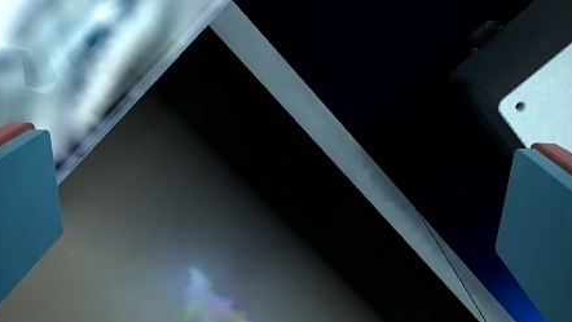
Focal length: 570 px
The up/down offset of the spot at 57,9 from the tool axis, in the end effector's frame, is 0.026m up.
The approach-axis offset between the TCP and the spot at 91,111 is 0.053m.
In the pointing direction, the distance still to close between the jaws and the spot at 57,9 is 0.059m.
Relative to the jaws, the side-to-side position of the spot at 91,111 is 0.056m to the left.
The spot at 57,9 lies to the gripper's left.
